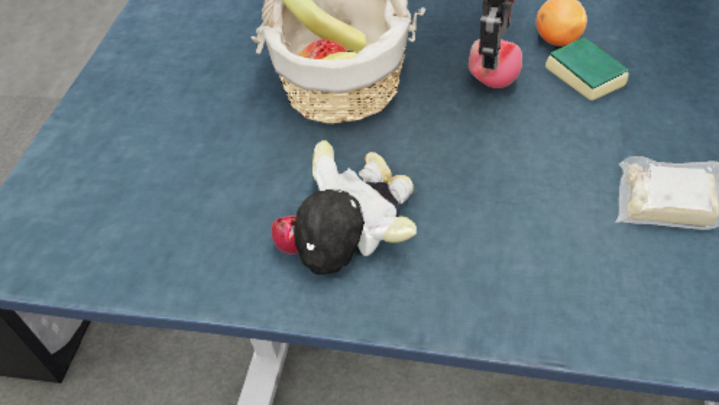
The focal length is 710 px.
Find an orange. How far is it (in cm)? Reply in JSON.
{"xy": [560, 15], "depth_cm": 107.8}
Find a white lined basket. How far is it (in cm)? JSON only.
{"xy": [353, 84], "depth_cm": 94.2}
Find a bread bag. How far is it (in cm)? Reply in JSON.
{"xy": [661, 188], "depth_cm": 86.8}
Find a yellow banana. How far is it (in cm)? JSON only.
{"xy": [298, 5], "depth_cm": 102.0}
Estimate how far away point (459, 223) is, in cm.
90.0
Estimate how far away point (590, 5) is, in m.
1.198
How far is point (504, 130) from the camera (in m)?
1.007
